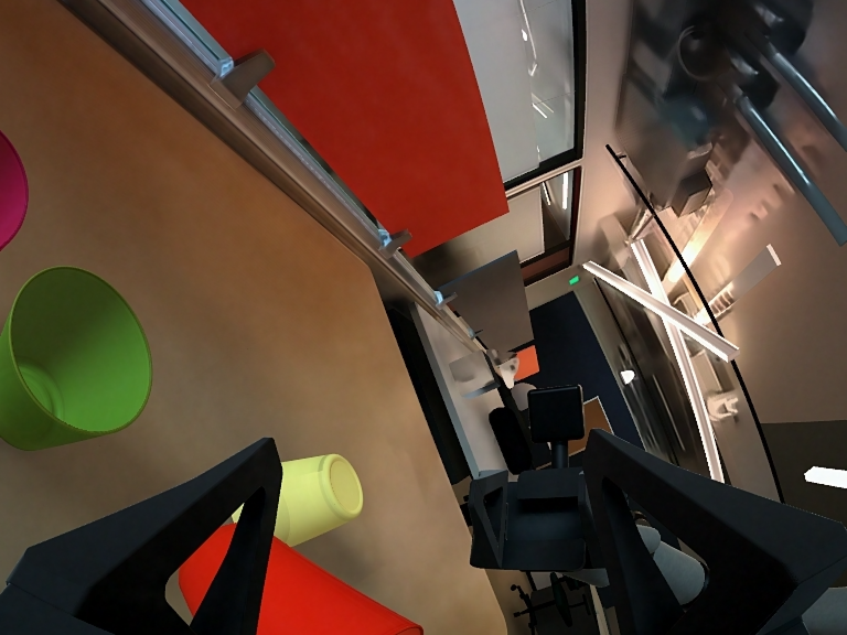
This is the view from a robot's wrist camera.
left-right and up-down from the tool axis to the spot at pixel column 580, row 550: 9.3 centimeters to the right, 13.6 centimeters down
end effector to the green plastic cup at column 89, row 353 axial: 6.6 centimeters
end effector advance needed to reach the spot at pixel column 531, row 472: 11.0 centimeters
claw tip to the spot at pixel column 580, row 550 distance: 17.3 centimeters
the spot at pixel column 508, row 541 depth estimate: 23.8 centimeters
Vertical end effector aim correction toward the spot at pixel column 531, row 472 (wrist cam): down
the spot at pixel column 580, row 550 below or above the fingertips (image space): below
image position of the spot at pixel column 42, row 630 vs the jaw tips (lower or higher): lower
